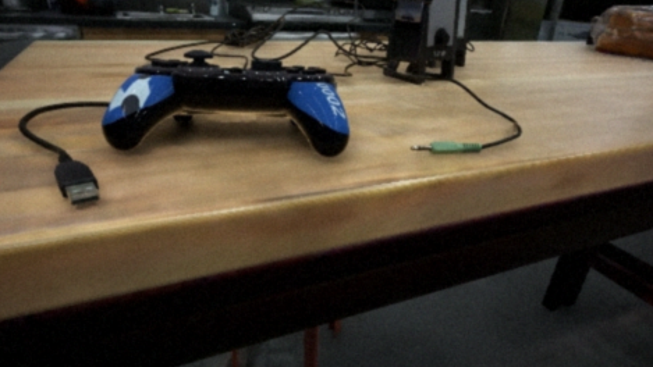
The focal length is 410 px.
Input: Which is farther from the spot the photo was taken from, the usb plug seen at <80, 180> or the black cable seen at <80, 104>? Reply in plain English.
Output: The black cable is deeper.
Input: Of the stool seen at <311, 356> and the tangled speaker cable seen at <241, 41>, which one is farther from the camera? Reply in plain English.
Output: The stool is further away.
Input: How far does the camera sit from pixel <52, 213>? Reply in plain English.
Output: Roughly 0.189 metres from the viewpoint.
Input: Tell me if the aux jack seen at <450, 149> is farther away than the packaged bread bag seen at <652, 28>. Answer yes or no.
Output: No
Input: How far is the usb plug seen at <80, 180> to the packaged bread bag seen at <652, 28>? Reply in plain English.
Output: About 1.005 metres apart.
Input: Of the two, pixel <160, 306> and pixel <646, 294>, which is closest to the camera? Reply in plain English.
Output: I'd say pixel <160, 306>.
